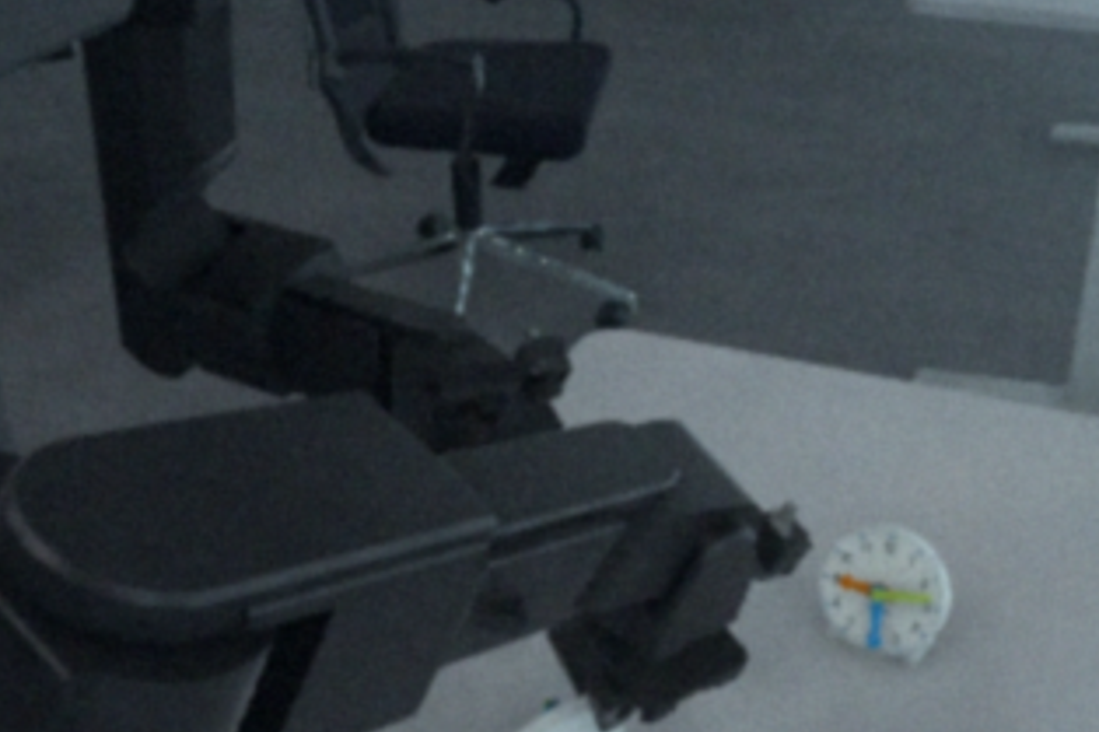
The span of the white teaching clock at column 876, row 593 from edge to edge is 3.7 inches.
